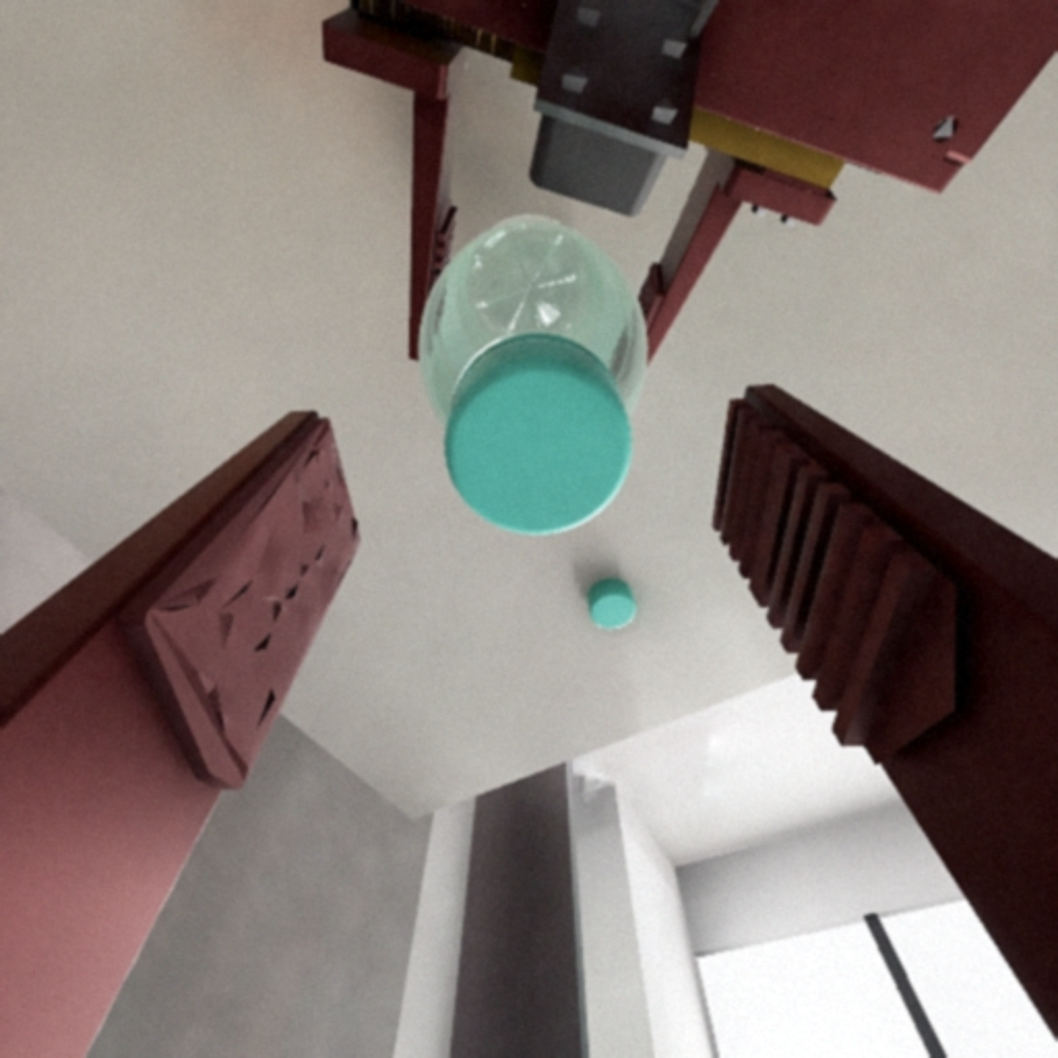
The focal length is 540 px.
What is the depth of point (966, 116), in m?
0.111
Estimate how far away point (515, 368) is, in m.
0.083
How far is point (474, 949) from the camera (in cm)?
56.2
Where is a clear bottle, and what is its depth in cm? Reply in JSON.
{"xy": [585, 292], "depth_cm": 11.4}
